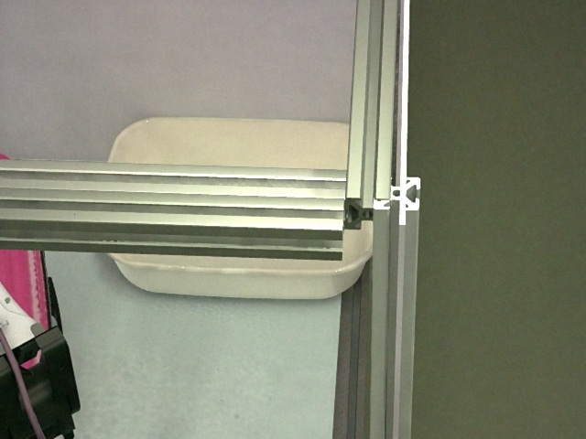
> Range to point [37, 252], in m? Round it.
It's roughly 2.5 m from the lens.
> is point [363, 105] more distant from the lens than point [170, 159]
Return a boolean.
false
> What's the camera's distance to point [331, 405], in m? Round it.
2.5 m.
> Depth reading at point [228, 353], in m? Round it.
About 2.6 m.
